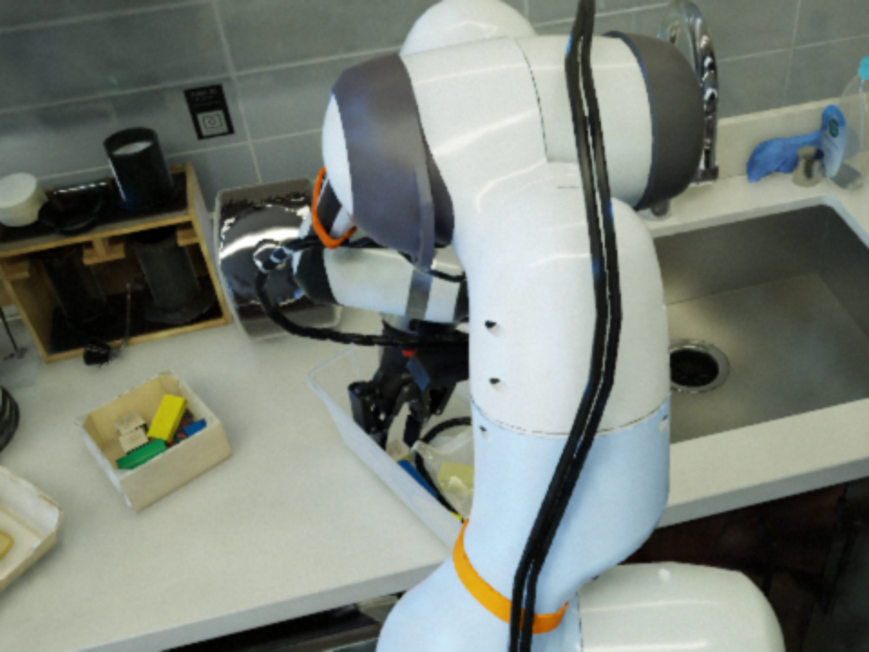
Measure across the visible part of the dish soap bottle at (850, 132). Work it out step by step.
Physical span ~ 17.9 cm
Endpoints: (845, 189), (855, 76)
Span in pixels = sqrt((855 - 845)**2 + (189 - 76)**2) = 113 px
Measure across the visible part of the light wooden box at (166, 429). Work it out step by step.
Physical span ~ 13.9 cm
Endpoints: (101, 469), (206, 406)
Span in pixels = sqrt((206 - 101)**2 + (469 - 406)**2) = 122 px
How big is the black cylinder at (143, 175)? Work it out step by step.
Physical span ~ 10.7 cm
Endpoints: (132, 128), (152, 209)
Span in pixels = sqrt((152 - 132)**2 + (209 - 128)**2) = 83 px
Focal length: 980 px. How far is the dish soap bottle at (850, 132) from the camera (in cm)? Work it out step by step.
Distance from the camera = focal length * physical span / span in pixels = 980 * 17.9 / 113 = 155.2 cm
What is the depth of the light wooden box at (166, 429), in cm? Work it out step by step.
Distance from the camera = focal length * physical span / span in pixels = 980 * 13.9 / 122 = 111.7 cm
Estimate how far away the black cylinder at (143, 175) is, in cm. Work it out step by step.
Distance from the camera = focal length * physical span / span in pixels = 980 * 10.7 / 83 = 126.3 cm
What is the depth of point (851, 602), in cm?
142.5
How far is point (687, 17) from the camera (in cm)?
119.7
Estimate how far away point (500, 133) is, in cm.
51.0
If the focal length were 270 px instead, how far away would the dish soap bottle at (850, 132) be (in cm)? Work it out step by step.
Distance from the camera = focal length * physical span / span in pixels = 270 * 17.9 / 113 = 42.8 cm
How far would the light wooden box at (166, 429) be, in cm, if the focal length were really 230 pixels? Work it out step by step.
Distance from the camera = focal length * physical span / span in pixels = 230 * 13.9 / 122 = 26.2 cm
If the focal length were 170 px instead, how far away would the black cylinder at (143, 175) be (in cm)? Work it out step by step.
Distance from the camera = focal length * physical span / span in pixels = 170 * 10.7 / 83 = 21.9 cm
